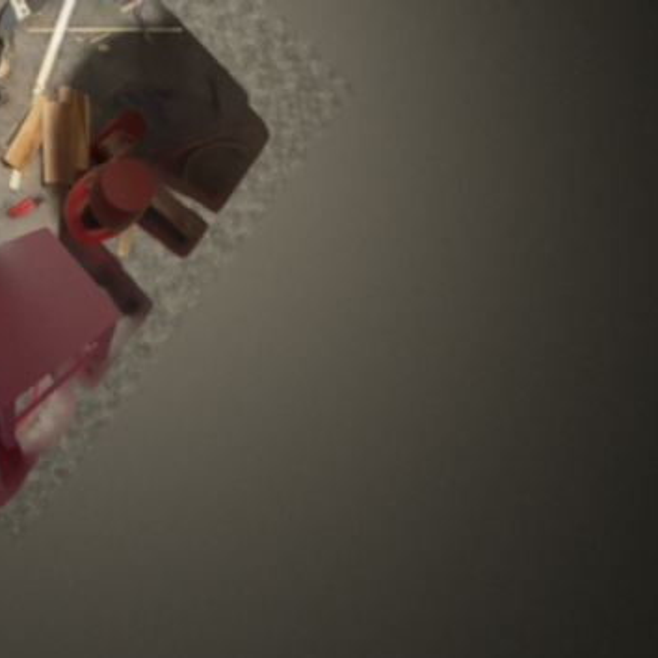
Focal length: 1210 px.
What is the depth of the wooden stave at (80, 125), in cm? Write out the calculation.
True size: about 20.6 cm
Endpoints: (80, 91), (80, 169)
Size in pixels = 169 - 91 = 78 px
Distance = focal length * true size / size in pixels = 1210 * 20.6 / 78 = 319.6 cm
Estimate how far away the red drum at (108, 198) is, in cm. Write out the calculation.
True size: about 17.3 cm
Endpoints: (84, 174), (133, 223)
Size in pixels = sqrt((133 - 84)^2 + (223 - 174)^2) = 69 px
Distance = focal length * true size / size in pixels = 1210 * 17.3 / 69 = 303.4 cm
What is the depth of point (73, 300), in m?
2.815
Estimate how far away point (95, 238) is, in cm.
311.7
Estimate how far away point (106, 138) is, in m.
3.027
